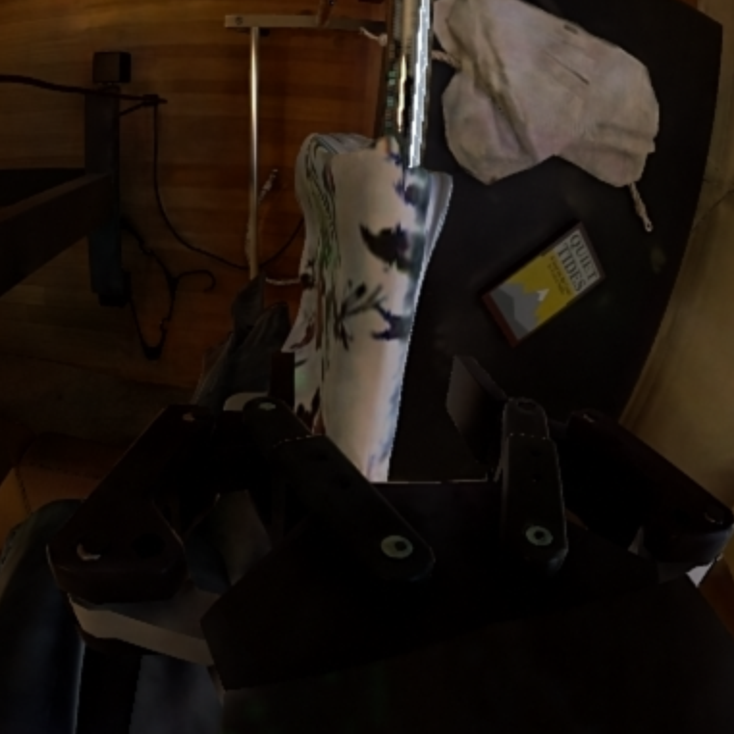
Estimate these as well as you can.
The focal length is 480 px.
closer one (the book at (553, 270), the floral cloth at (355, 251)) = The floral cloth
pixel (66, 646) vs the white cloth at (492, 112) closest = Pixel (66, 646)
spatial distance the book at (553, 270) to the white cloth at (492, 112) = 25.2 centimeters
real distance the floral cloth at (355, 251) to pixel (66, 646) = 19.0 centimeters
line length pixel (403, 540) to pixel (661, 166) = 77.1 centimeters
farthest of pixel (609, 162) and pixel (403, 540) = Pixel (609, 162)
